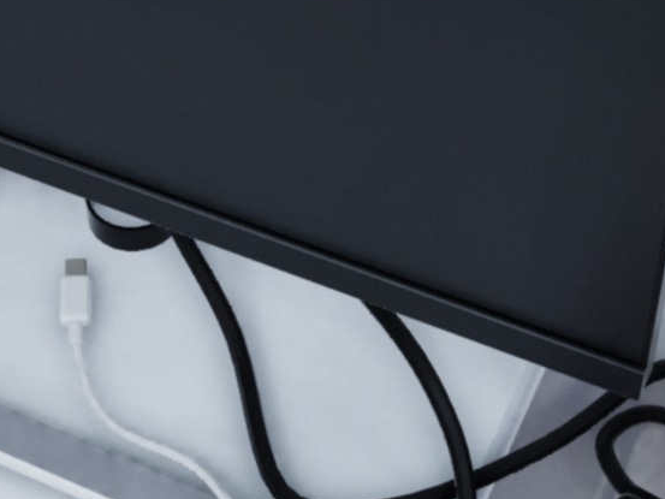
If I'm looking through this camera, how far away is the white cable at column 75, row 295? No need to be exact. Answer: 74 centimetres
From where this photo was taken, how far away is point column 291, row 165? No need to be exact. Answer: 61 centimetres
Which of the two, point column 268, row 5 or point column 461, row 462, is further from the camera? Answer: Point column 461, row 462
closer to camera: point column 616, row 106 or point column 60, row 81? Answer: Point column 616, row 106
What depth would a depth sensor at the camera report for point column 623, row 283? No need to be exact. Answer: 59 centimetres
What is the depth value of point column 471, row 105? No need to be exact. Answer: 56 centimetres
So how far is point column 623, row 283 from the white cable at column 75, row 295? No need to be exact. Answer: 22 centimetres
